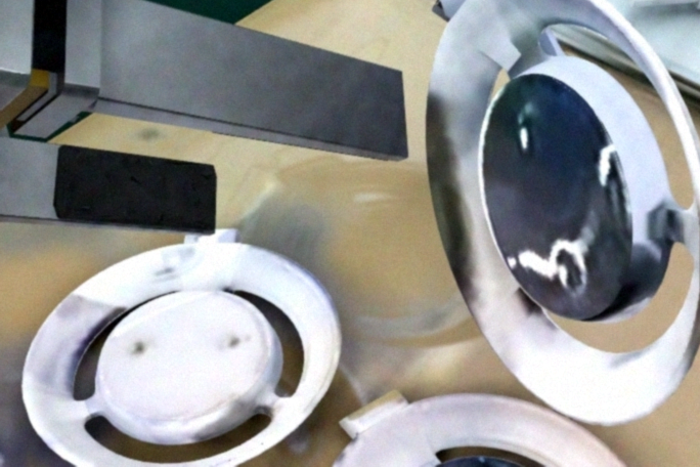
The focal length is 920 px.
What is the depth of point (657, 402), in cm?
24.3
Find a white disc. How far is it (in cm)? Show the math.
Location: (198, 354)
Edge pixels: (30, 422), (333, 301)
Size in the image = √((333 - 30)² + (422 - 301)²) = 326 px
Actual size ≈ 13.6 cm
Distance = focal length × actual size / size in the image = 920 × 13.6 / 326 = 38.4 cm
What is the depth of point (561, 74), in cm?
26.3
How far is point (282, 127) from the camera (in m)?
0.20
